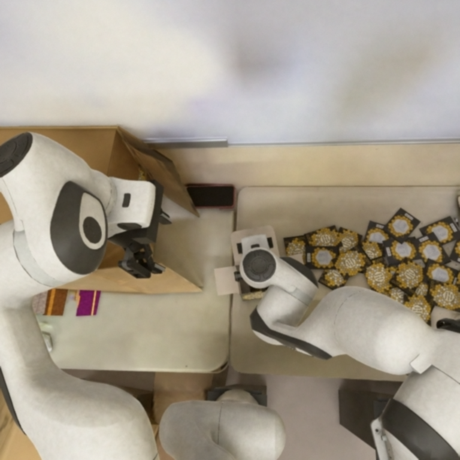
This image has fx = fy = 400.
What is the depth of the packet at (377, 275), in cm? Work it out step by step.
Physical size ≈ 7.5 cm
Endpoints: (367, 280), (389, 270)
Size in pixels = sqrt((389 - 367)^2 + (280 - 270)^2) = 24 px
Depth = focal length * physical size / size in pixels = 400 * 7.5 / 24 = 125.0 cm
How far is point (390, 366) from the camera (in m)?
0.54
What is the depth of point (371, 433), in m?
1.18
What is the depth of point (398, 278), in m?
1.19
